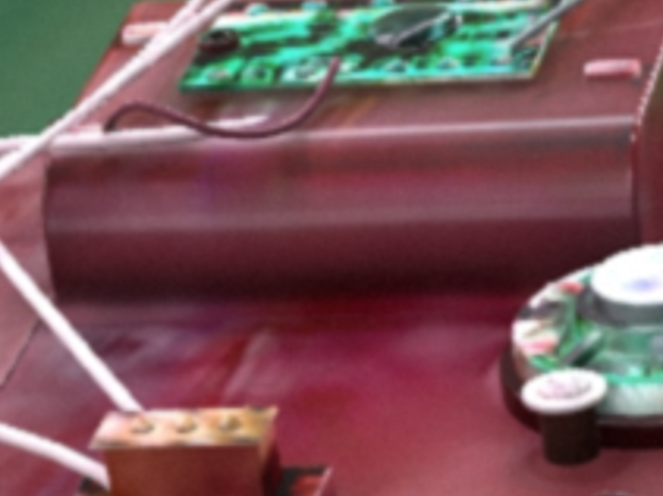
Question: Find the depth of the point at (416, 456). Answer in m. Round it. Return JSON.
Answer: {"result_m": 0.50}

Question: Please tell me the depth of the point at (315, 290) as seen from the camera. Answer in m. Round it. Return JSON.
Answer: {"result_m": 0.53}

Question: More than 1.1 m between the camera and the point at (586, 387)? Return JSON.
Answer: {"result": false}

Question: What distance is there between the point at (535, 10) and the point at (51, 174)? Answer in m. Round it. Return JSON.
Answer: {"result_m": 0.05}

Question: Say the depth of the point at (20, 472). Answer in m. Round it. Return JSON.
Answer: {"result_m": 0.51}

Question: What depth would a depth sensor at the camera report for the point at (51, 174)? Answer in m. Round it. Return JSON.
Answer: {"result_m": 0.53}

Question: What's the depth of the point at (535, 10) in this frame? Answer in m. Round it. Return JSON.
Answer: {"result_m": 0.55}

Question: From the camera, how far is the point at (557, 258)? Answer in m. Round it. Return JSON.
Answer: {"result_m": 0.52}

